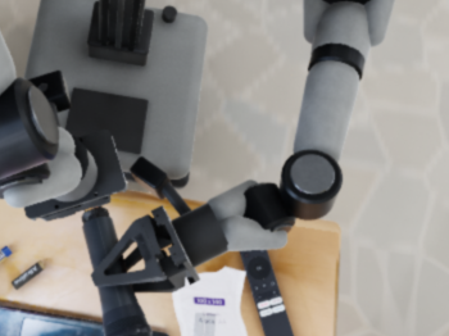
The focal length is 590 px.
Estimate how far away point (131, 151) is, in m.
1.511
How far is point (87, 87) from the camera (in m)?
1.549
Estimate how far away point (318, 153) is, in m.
0.639
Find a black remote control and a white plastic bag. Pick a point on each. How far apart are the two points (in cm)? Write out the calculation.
Black remote control: at (275, 307), depth ≈ 84.6 cm
White plastic bag: at (202, 325), depth ≈ 82.4 cm
Difference in the image plane ≈ 10.8 cm
Depth difference = 84.6 - 82.4 = 2.2 cm
Total distance = sqrt(difference in the image plane^2 + depth difference^2) = sqrt(10.8^2 + 2.2^2) = 11.0 cm
